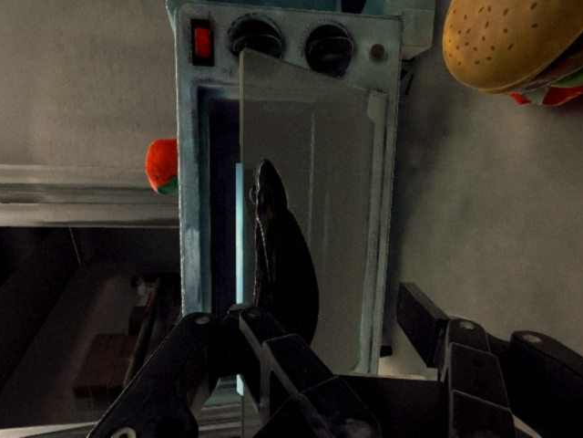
Q1. Are my fingertips within 18 cm of pixel (x=533, y=250)? Reply YES or NO.
A1. YES

Q2. Are my fingertips within 7.7 cm of pixel (x=192, y=262)? Reply YES or NO.
A2. NO

Q3. Are my fingertips within 9.4 cm of pixel (x=402, y=357)? Reply YES or NO.
A3. NO

